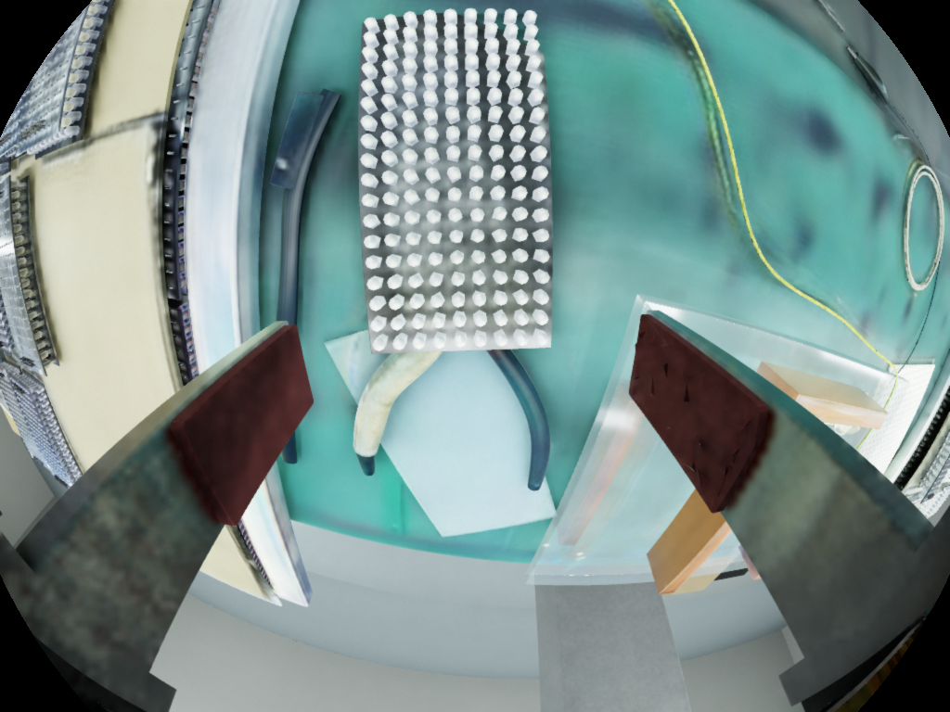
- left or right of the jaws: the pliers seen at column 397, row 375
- Left
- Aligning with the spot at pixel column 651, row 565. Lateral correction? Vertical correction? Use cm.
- Right by 10.7 centimeters, down by 14.8 centimeters
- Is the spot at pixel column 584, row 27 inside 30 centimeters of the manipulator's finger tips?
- Yes
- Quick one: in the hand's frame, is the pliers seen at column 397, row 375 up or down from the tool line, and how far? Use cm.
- Down by 3.0 centimeters
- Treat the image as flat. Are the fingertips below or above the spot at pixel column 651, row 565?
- Above
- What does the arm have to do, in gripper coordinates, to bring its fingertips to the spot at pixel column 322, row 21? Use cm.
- Left by 5.9 centimeters, up by 12.1 centimeters, forward by 6.5 centimeters
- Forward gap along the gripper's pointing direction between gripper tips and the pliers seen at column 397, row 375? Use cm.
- About 5.3 centimeters
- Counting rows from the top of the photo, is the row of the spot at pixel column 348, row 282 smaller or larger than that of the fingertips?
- Smaller
